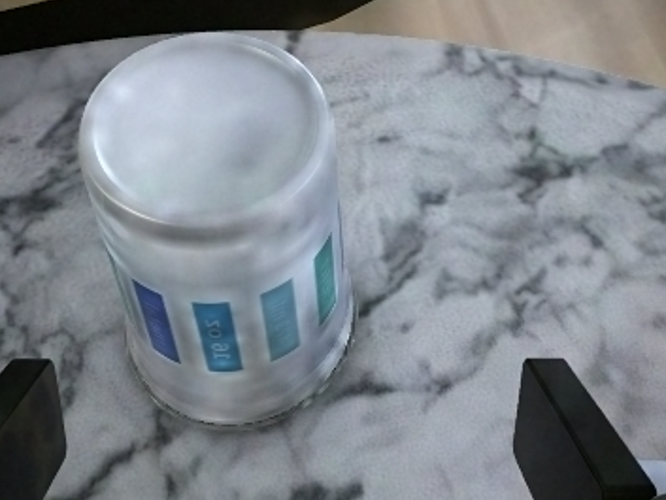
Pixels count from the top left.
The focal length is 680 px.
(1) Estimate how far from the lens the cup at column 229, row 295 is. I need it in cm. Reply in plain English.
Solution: It's about 18 cm away.
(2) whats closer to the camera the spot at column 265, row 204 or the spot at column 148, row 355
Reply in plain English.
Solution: Pretty sure it's the spot at column 265, row 204.
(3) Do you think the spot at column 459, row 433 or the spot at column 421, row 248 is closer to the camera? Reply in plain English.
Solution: The spot at column 459, row 433 is closer.
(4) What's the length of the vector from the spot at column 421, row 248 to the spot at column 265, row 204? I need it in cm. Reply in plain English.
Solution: I get 15 cm.
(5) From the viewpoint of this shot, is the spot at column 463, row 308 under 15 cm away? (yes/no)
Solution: No
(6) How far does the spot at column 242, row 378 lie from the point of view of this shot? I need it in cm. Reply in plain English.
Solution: Its depth is about 23 cm.
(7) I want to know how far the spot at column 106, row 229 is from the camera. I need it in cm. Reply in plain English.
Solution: 18 cm or so.
